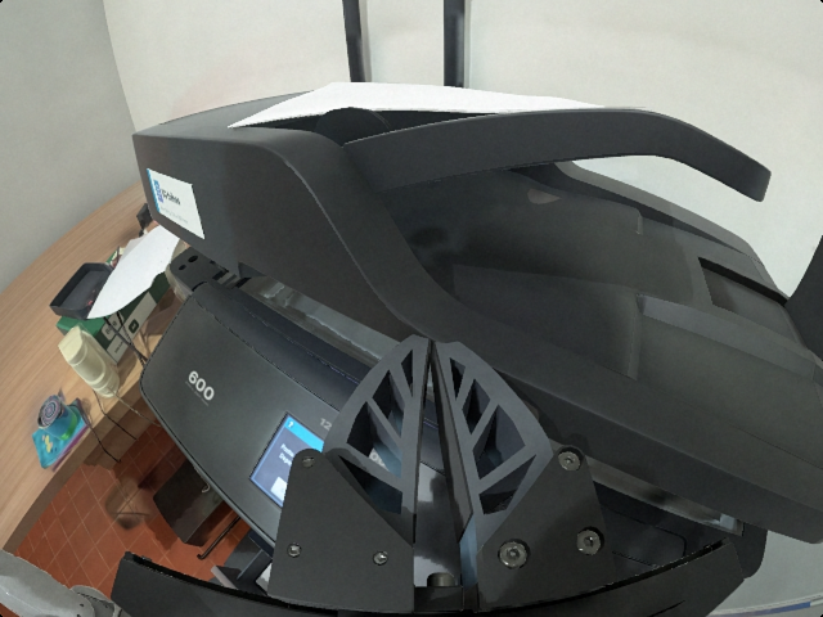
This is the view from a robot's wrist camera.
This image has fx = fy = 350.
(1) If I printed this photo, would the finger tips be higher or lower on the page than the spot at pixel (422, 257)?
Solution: lower
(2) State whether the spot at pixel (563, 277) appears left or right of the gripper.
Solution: right
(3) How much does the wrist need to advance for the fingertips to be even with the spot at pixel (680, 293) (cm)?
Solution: 3.1 cm
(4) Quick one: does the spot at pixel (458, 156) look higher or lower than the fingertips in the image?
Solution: higher
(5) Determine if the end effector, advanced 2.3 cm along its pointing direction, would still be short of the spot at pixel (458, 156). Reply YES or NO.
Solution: NO
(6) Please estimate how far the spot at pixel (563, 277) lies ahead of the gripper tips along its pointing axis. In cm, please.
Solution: 5.1 cm
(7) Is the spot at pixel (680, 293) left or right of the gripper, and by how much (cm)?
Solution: right 13.7 cm
